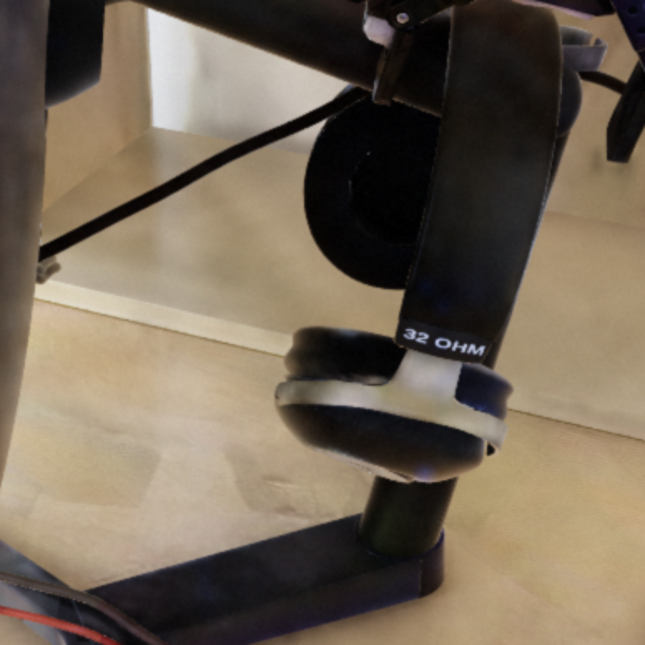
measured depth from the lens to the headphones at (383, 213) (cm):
78.4
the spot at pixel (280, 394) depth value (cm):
69.1
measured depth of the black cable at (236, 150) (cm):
68.7
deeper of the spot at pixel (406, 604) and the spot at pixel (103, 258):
spot at pixel (103, 258)
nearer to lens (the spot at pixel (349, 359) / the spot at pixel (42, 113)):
spot at pixel (42, 113)
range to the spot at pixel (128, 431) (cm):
93.4
